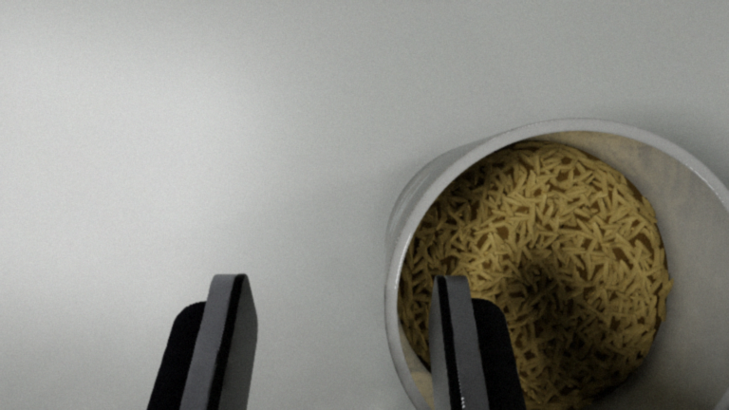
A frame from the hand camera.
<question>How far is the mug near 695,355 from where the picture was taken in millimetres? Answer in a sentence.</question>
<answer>The camera is separated from the mug near 695,355 by 139 millimeters.</answer>
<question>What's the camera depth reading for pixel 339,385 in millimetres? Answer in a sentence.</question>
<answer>The estimated depth of pixel 339,385 from the camera is 219 millimeters.</answer>
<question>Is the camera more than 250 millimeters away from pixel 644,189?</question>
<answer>No</answer>
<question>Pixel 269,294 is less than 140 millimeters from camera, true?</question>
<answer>No</answer>
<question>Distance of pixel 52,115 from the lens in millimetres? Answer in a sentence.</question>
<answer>In camera coordinates, pixel 52,115 has a depth of 214 millimeters.</answer>
